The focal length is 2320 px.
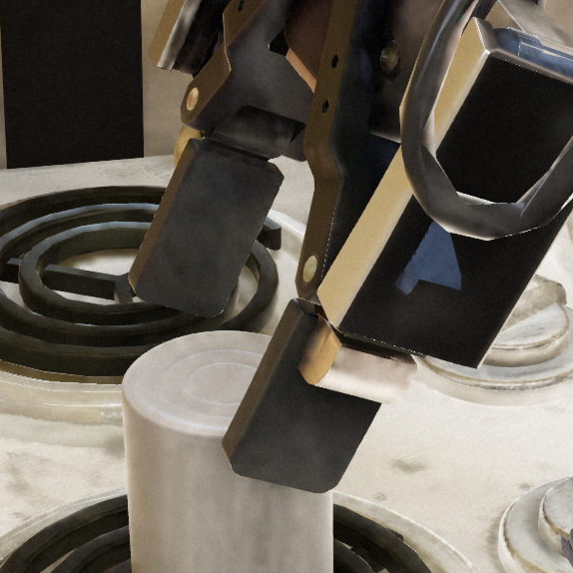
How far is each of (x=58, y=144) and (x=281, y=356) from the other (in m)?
0.333

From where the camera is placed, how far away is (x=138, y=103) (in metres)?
0.749

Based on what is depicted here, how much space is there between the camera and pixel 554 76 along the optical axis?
1.262 ft

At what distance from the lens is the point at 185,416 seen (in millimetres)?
462

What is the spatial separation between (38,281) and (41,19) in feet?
0.388

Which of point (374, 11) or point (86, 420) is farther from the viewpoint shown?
point (86, 420)

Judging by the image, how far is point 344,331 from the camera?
0.418m

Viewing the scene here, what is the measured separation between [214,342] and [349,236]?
91 mm

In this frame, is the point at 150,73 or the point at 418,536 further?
the point at 150,73

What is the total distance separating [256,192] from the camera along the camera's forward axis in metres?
0.497

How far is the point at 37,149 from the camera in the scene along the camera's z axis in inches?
29.51

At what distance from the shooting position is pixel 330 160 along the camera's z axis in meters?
0.421

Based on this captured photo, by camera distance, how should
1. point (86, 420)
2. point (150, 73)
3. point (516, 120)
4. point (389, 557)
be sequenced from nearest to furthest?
1. point (516, 120)
2. point (389, 557)
3. point (86, 420)
4. point (150, 73)

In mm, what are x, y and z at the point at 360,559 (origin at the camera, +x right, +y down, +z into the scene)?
(17, 62, 526)

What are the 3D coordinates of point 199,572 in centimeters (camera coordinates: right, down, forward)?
(-1.8, 5.8, 47.2)

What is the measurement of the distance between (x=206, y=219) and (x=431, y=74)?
0.205 m

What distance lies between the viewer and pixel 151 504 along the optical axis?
47.2 cm

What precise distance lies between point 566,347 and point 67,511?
0.511 feet

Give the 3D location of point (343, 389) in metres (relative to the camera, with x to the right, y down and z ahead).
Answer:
(0.011, 0.019, 0.426)

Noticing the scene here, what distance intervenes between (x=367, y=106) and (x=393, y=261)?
39 mm

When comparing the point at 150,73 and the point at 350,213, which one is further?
the point at 150,73

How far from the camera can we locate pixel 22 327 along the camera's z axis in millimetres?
627

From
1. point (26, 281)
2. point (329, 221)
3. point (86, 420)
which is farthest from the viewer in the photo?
point (26, 281)
